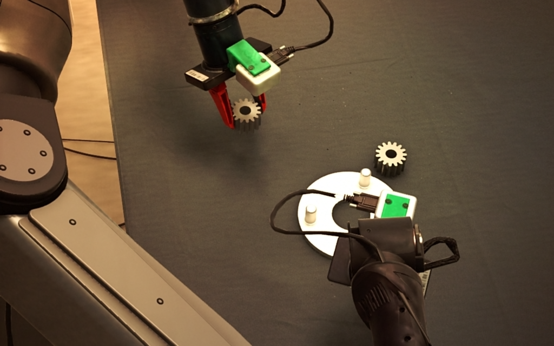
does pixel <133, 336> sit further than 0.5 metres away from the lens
yes
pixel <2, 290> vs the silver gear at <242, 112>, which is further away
the silver gear at <242, 112>
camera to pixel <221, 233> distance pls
1.26 metres
